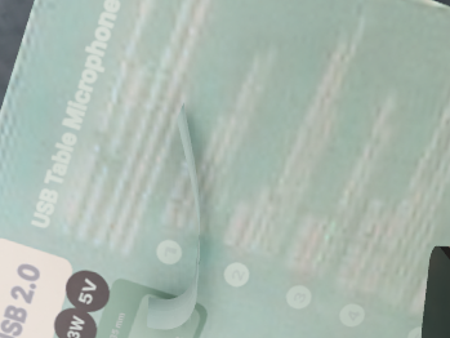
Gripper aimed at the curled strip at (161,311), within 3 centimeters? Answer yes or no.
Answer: no
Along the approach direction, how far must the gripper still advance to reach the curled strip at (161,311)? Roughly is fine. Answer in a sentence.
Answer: The axial distance from the jaws to the curled strip at (161,311) is 9 centimeters.
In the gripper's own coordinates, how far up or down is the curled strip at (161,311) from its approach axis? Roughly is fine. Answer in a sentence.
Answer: The up/down offset of the curled strip at (161,311) from the tool axis, in the gripper's own frame, is 5 centimeters down.
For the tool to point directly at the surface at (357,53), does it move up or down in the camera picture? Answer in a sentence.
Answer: For the jaws to point directly at the surface at (357,53), the camera frame direction is up.
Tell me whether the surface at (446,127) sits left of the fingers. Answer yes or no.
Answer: no
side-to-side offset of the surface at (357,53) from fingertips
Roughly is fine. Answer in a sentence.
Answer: The lateral shift required before the jaws line up with the surface at (357,53) is 5 centimeters to the right.
